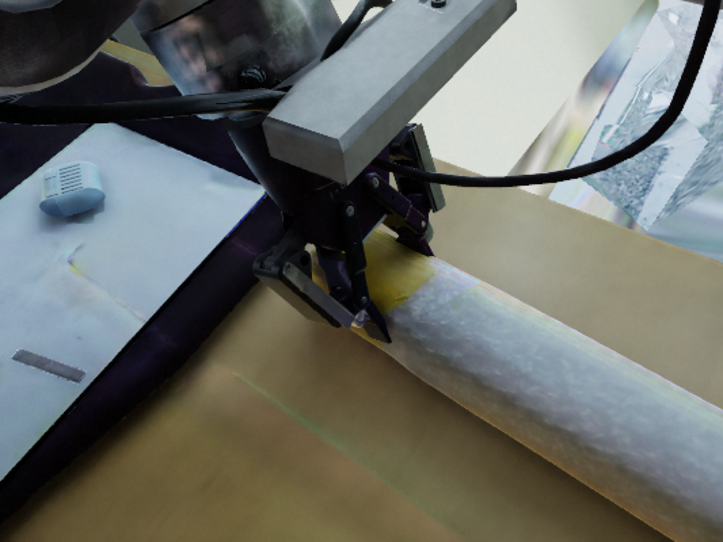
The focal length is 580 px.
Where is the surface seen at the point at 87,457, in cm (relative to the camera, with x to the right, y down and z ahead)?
(-18.3, 12.5, 39.2)

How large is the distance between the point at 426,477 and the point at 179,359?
7.41 inches

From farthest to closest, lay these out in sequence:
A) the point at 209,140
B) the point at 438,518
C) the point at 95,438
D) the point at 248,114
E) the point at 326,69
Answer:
the point at 209,140, the point at 95,438, the point at 438,518, the point at 248,114, the point at 326,69

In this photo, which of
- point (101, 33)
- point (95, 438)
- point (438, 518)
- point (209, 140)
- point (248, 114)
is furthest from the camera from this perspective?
point (209, 140)

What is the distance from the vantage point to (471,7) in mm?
257

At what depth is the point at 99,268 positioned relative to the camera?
1.476 feet

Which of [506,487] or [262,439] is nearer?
[506,487]

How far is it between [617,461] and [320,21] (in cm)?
27.1

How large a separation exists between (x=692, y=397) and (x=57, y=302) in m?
0.428

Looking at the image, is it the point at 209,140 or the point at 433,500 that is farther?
the point at 209,140

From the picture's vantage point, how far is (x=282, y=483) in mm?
372

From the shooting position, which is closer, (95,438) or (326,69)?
(326,69)

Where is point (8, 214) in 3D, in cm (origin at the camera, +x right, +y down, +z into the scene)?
(-29.4, -4.7, 49.1)

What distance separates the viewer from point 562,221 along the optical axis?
47.8 cm

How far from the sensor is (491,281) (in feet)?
1.474

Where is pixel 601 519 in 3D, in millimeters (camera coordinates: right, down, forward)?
(144, 149, 345)

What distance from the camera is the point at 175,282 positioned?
438 mm

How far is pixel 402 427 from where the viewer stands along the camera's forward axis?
387 millimetres

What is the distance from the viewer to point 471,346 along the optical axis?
35.0cm

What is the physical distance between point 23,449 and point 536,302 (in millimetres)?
361

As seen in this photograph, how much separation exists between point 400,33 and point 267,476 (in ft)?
0.910

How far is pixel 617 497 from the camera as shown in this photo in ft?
1.061

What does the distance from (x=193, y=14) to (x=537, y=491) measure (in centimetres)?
32.4
